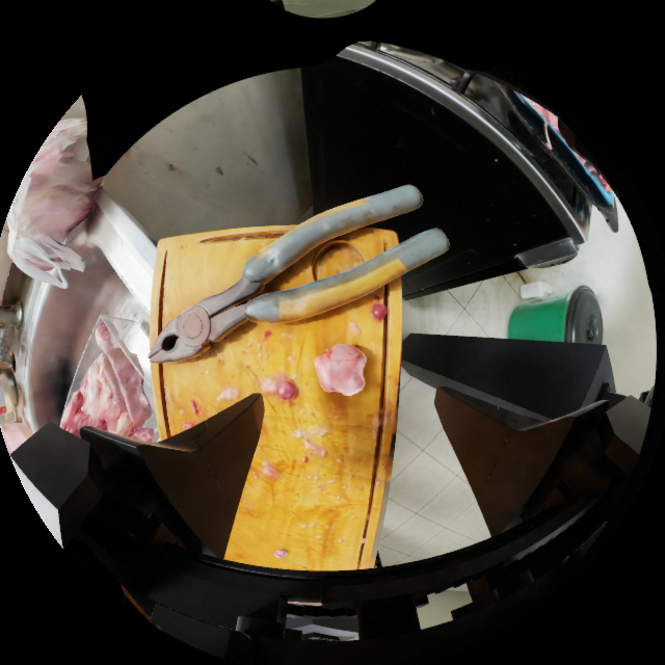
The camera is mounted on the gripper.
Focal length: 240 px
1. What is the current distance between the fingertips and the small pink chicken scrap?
About 1.1 in
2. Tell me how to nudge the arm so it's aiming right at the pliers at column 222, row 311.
2.9 in left / 1.5 in up
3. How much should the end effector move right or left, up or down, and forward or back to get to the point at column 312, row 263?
0.8 in left / 2.5 in up / 2.2 in forward
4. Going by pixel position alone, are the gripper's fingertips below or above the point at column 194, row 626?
Above
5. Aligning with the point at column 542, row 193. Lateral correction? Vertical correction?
9.3 in right / 6.8 in up
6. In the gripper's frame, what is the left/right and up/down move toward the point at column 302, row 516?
1.3 in left / 4.7 in down
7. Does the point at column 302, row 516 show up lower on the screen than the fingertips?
Yes
